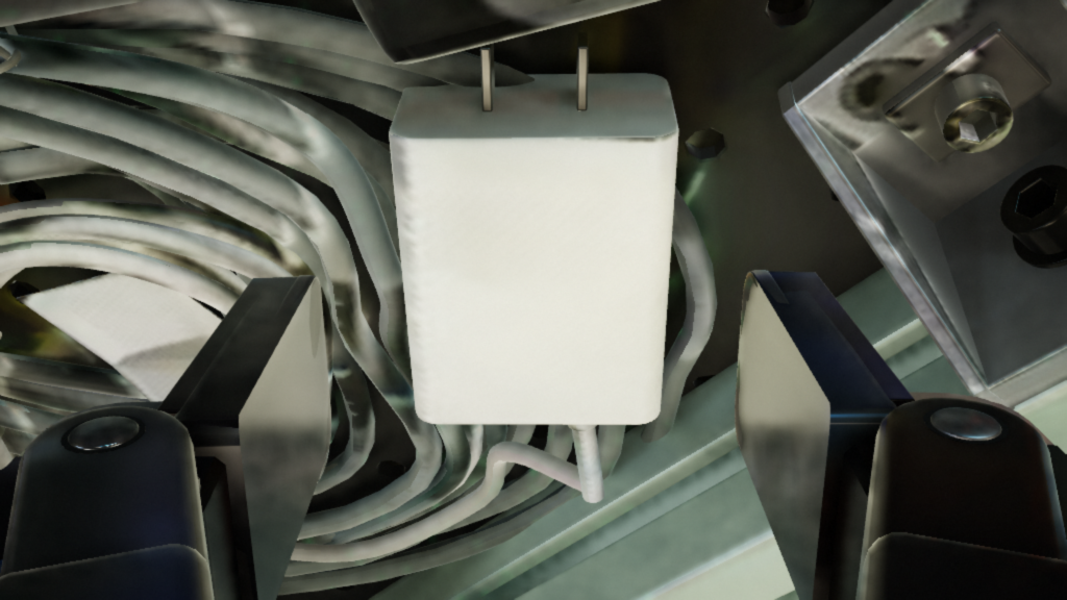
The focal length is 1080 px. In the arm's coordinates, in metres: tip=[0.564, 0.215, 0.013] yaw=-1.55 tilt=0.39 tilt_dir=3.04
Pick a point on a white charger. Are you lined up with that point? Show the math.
White charger: at (538, 280)
Spot straight below the gripper: (543, 220)
Error right in the picture ≈ 0.000 m
Error up in the picture ≈ -0.009 m
Picture right, in the arm's axes = (cos(yaw), sin(yaw)) = (cos(-1.55), sin(-1.55)) = (0.021, -1.000)
Picture up, in the arm's axes = (-sin(yaw), cos(yaw)) = (1.000, 0.021)
Move = error right * picture right + error up * picture up = 0.000 * (0.021, -1.000) + (-0.009) * (1.000, 0.021) = (-0.009, 0.000) m
New position = tip + move = (0.564, 0.215) + (-0.009, 0.000) = (0.555, 0.215) m
Distance to move = sqrt((-0.009)^2 + 0.000^2) = 0.009 m
Lined up (within 0.02 m)? 0.009 < 0.02, so yes
